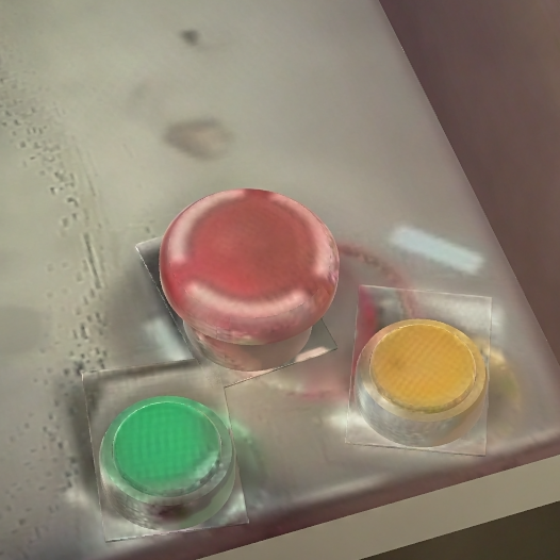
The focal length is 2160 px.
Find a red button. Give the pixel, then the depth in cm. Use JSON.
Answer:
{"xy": [275, 249], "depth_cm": 47.4}

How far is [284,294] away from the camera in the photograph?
1.534 feet

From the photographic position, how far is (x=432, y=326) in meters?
0.482

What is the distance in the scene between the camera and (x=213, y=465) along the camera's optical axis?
0.459 meters

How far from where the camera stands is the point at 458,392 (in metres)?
0.472

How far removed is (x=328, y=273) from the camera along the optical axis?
0.472 m

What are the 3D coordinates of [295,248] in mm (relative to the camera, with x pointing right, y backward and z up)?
(3, -474, 7)

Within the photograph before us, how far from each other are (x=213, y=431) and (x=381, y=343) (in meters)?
0.044

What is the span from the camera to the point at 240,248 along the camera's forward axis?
0.473 m

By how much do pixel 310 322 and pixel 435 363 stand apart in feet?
0.098

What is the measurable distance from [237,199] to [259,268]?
0.020 m

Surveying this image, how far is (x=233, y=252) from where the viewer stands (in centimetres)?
47.3

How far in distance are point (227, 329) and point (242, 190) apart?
0.036m

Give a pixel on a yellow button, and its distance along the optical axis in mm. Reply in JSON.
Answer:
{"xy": [431, 385], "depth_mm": 473}

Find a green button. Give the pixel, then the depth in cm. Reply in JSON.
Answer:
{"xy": [181, 434], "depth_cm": 46.4}

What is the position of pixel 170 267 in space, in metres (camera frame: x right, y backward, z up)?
(-0.024, -0.472, 0.003)

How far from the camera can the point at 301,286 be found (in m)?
0.469
